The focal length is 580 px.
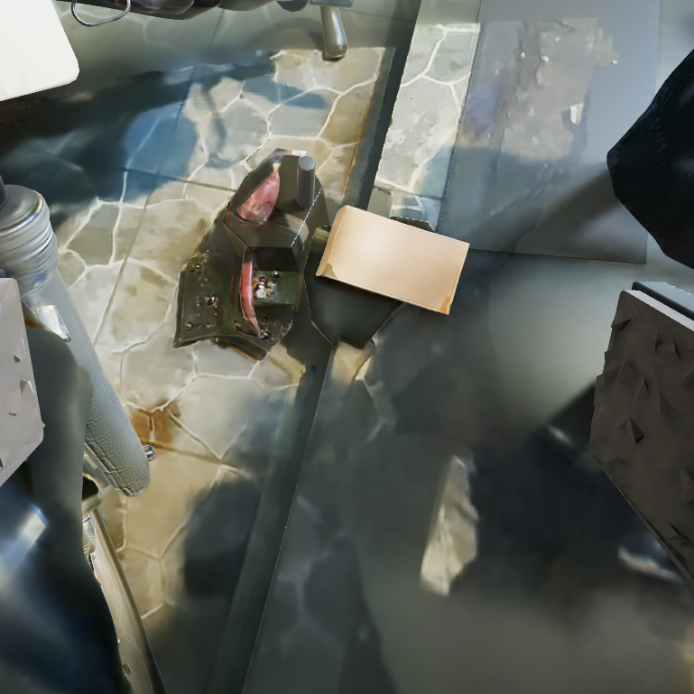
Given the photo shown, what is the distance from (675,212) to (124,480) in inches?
20.22

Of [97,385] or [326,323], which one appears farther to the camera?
[326,323]

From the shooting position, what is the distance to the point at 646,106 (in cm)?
90.3

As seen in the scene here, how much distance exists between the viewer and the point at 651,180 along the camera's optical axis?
0.454 meters

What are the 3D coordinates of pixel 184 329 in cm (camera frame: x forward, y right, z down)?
(89.0, -25.2, -2.7)

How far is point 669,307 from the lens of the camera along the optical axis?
0.230 ft

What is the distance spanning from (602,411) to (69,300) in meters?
0.401

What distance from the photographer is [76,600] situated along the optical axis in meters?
0.312

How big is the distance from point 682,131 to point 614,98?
1.753ft

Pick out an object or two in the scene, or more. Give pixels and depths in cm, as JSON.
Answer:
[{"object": "dark angular machine", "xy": [271, 222], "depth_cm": 83.5}]

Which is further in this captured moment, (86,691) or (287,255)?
(287,255)

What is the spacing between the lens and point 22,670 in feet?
0.940

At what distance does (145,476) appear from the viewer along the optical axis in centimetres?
56.8

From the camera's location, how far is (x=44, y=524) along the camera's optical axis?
1.004 ft

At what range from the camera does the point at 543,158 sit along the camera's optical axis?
88.0 cm

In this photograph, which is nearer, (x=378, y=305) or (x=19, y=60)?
(x=19, y=60)

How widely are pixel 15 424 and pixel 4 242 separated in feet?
0.968

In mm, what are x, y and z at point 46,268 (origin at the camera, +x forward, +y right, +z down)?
(354, -187, -49)
